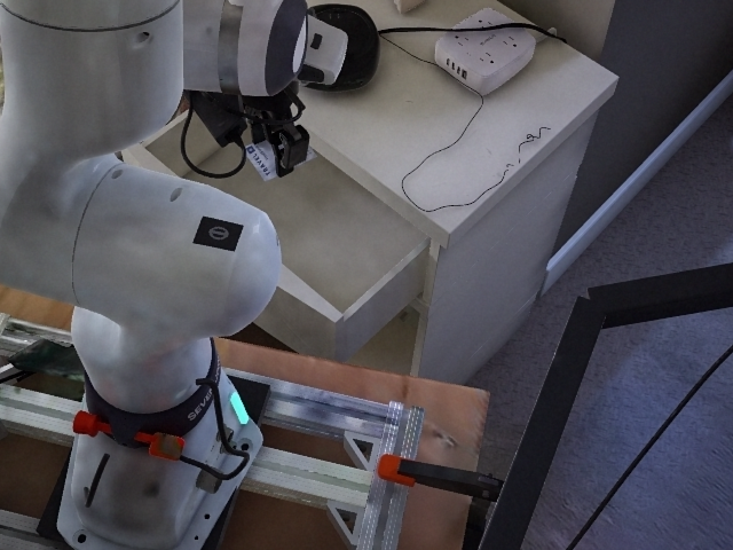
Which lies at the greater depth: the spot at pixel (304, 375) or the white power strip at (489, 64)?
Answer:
the white power strip at (489, 64)
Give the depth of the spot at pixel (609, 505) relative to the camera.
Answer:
about 5.8 feet
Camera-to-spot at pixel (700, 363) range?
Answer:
about 6.3 feet
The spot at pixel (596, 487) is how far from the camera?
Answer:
about 5.8 feet
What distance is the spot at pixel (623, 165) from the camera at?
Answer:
about 6.3 feet
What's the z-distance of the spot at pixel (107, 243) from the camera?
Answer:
about 2.2 feet
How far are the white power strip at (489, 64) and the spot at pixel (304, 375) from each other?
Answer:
about 1.7 feet
